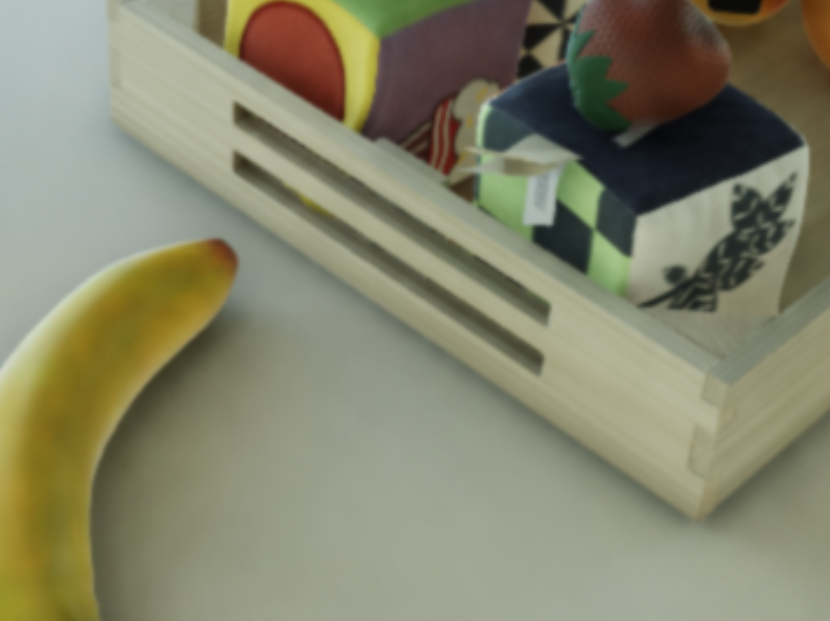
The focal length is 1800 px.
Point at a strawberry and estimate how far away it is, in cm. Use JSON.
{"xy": [650, 71], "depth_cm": 53.5}
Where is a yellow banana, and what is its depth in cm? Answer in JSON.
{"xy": [38, 462], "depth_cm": 47.5}
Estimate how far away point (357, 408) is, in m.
0.564
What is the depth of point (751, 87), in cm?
73.7
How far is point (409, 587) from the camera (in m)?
0.508
